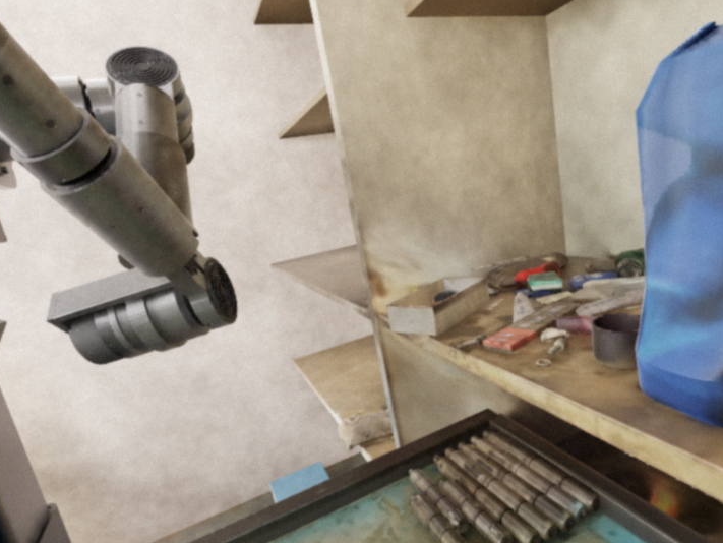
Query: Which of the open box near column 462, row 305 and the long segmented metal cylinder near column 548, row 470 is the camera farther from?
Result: Farther: the open box
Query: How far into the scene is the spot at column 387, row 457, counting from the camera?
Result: About 47.7 cm from the camera.
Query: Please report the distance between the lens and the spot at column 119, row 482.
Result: Around 159.6 cm.
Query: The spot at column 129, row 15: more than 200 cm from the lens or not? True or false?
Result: False.
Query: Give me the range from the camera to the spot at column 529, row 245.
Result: The camera is 83.9 cm from the spot at column 529, row 245.
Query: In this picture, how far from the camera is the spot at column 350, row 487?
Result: The camera is 44.3 cm from the spot at column 350, row 487.
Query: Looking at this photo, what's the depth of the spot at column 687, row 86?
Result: Somewhere near 28.1 cm.
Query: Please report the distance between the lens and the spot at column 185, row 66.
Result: It's roughly 155.1 cm from the lens.
